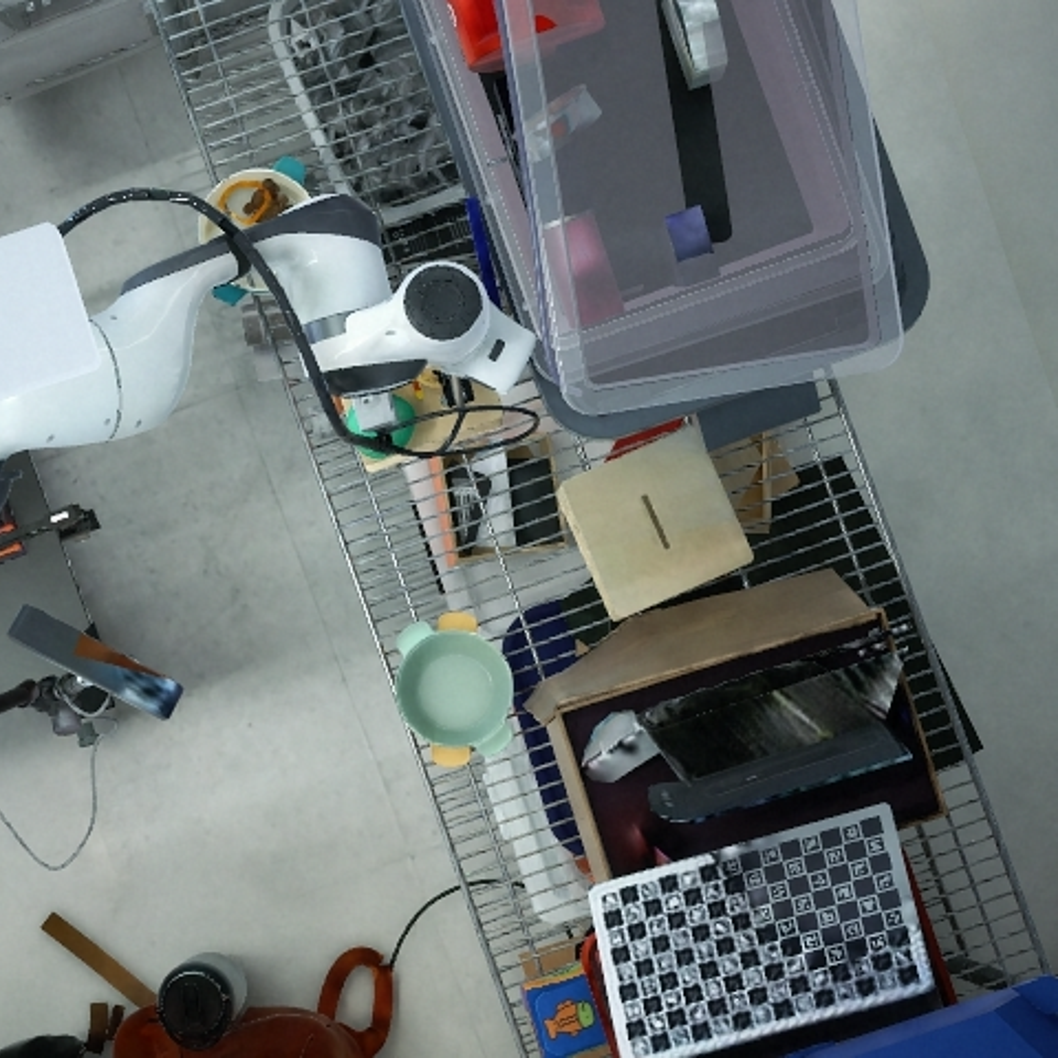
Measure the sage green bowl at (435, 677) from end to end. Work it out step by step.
Real size ≈ 11.9 cm
Edge pixels: (394, 686), (513, 692)
Size in pixels = √((513 - 394)² + (692 - 686)²) = 119 px
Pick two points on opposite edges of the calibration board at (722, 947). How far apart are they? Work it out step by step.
Real size ≈ 30.0 cm
Edge pixels: (604, 979), (912, 896)
Size in pixels = √((912 - 604)² + (979 - 896)²) = 319 px
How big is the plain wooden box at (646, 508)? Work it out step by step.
Real size ≈ 15.0 cm
Edge pixels: (623, 454), (684, 592)
Size in pixels = √((684 - 623)² + (592 - 454)²) = 151 px
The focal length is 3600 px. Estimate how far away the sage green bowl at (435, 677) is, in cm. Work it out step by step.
Depth = focal length × real size / size in pixels = 3600 × 11.9 / 119 = 360.0 cm
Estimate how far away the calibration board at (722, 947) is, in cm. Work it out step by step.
Depth = focal length × real size / size in pixels = 3600 × 30.0 / 319 = 338.6 cm
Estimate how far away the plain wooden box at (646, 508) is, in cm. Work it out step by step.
Depth = focal length × real size / size in pixels = 3600 × 15.0 / 151 = 357.6 cm
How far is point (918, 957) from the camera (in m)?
3.31
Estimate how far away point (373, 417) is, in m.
3.39
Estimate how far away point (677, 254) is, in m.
3.37
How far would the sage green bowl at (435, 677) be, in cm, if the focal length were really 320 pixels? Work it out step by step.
Depth = focal length × real size / size in pixels = 320 × 11.9 / 119 = 32.0 cm
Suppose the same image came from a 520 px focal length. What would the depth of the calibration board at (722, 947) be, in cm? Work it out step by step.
Depth = focal length × real size / size in pixels = 520 × 30.0 / 319 = 48.9 cm
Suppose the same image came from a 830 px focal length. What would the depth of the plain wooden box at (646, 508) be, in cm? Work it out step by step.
Depth = focal length × real size / size in pixels = 830 × 15.0 / 151 = 82.5 cm
